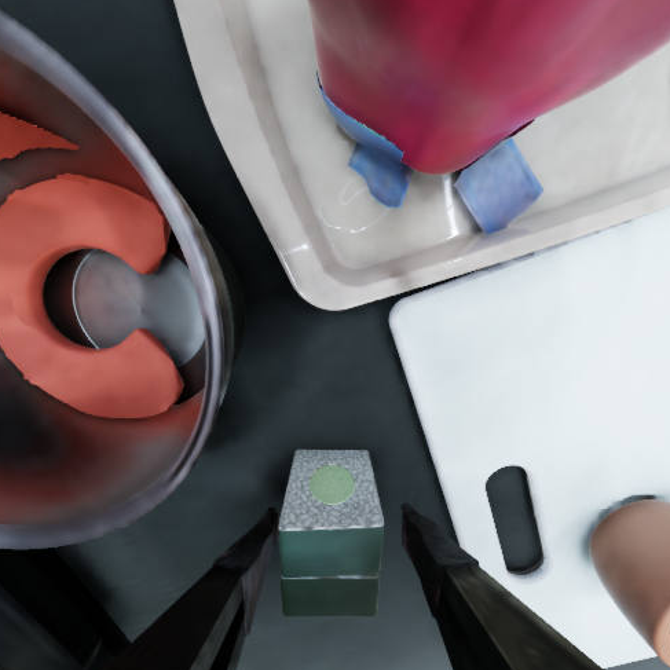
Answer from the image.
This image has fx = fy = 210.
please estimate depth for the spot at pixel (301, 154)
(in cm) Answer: 7.9
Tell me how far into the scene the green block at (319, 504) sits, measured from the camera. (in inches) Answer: 3.0
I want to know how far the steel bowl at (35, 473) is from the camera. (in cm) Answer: 6.9
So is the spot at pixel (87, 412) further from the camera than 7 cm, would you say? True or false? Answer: true
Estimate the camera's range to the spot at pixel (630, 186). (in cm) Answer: 7.8
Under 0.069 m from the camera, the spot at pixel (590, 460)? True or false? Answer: false
